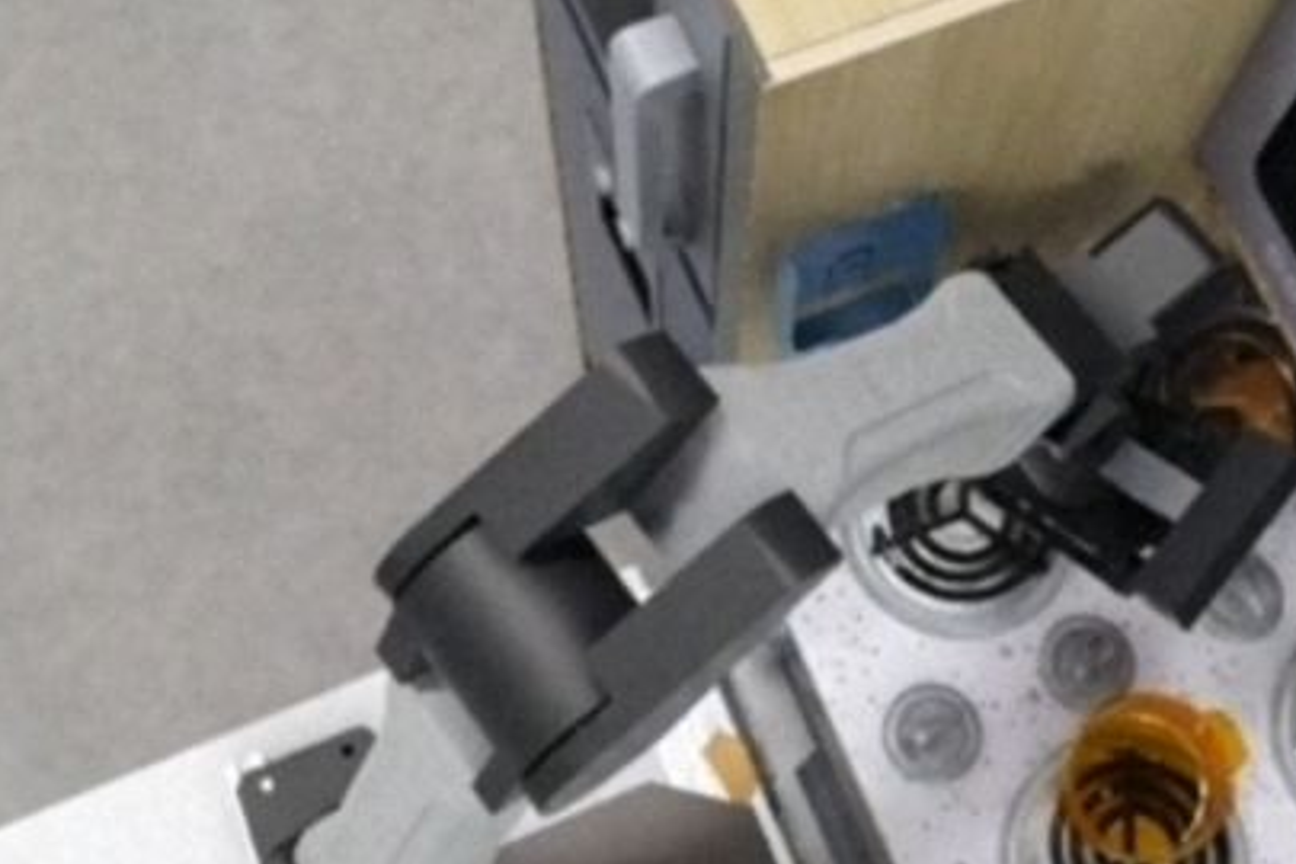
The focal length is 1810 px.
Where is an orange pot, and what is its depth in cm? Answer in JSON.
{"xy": [1160, 792], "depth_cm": 95.6}
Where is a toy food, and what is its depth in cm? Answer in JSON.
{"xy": [1268, 414], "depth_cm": 101.8}
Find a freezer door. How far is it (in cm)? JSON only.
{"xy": [670, 56], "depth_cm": 68.6}
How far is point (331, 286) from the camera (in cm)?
168.5
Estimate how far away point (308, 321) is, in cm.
167.1
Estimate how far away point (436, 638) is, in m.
0.55
